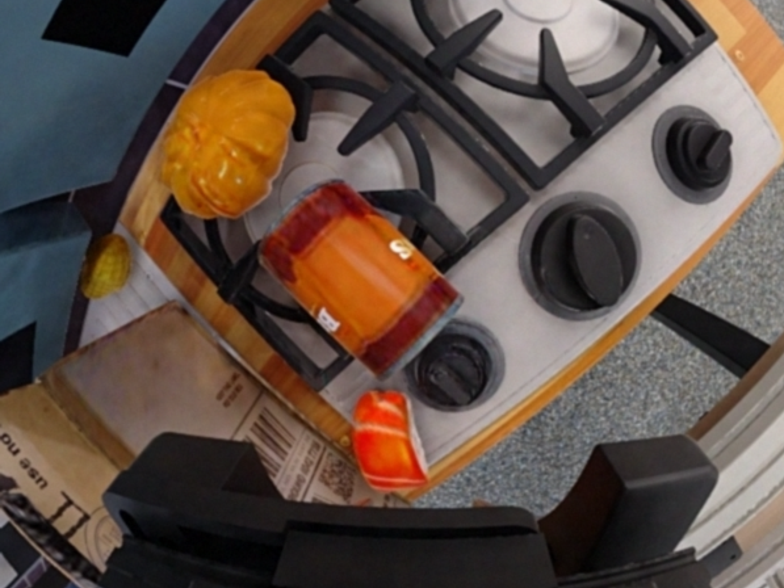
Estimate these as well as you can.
how much further does the gripper need to advance to be level with the orange toy pumpkin at x=235, y=168
Answer in cm. Leave out the unit. 1.8
In the image, to point at the yellow toy vegetable at x=105, y=256, up or down for the end effector? up
How far forward must the end effector still travel before its fingertips draw even with the stove knob at x=594, y=277 in cm? Leave out the unit. 2.8
Could you tell me the side and height adjustment to line the gripper up with the stove knob at x=594, y=277 in cm? right: 6.8; up: 9.5
How far above or below the gripper's pointing line does the orange toy pumpkin at x=235, y=168 sit in the in-hand camera in cm? up: 13.8
Is the orange toy pumpkin at x=235, y=168 left or right of the gripper, and by how much in cm? left: 6.7
Which way is the yellow toy vegetable at x=105, y=256 from the gripper, left or right? left
